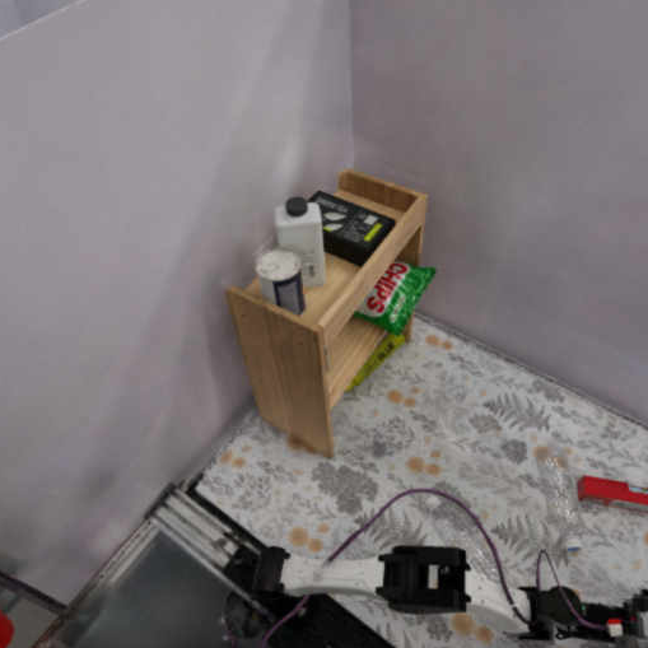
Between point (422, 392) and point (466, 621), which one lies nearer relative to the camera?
point (466, 621)

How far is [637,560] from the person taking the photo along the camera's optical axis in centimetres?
111.4

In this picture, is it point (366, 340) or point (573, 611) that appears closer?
point (573, 611)

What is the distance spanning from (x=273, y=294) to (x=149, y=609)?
69.2cm

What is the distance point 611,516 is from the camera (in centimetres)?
117.1

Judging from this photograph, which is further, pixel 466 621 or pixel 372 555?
pixel 372 555

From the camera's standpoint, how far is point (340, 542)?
3.822ft

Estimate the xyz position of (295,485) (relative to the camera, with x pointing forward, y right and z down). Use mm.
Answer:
(1247, -63, 361)

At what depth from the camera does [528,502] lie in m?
1.198

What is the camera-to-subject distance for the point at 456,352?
145.0cm

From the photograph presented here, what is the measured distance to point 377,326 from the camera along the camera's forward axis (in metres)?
1.243

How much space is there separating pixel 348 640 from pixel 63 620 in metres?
0.571

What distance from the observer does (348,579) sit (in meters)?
0.935

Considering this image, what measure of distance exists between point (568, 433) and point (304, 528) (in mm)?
642

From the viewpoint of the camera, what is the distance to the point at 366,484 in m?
1.241

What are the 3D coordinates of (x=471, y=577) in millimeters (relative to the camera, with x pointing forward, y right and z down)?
(887, 235, 403)

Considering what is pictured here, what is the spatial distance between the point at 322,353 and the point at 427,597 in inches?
16.40
